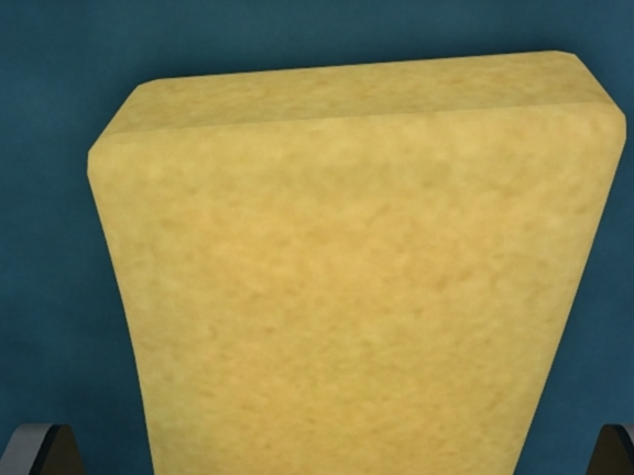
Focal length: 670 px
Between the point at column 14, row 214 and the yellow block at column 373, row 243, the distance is seventy-six millimetres.
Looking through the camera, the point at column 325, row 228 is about ninety-seven millimetres away.
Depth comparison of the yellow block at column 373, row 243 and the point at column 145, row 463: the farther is the point at column 145, row 463.
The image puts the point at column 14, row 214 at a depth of one hundred thirty-two millimetres.
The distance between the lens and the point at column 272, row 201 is ninety-four millimetres.
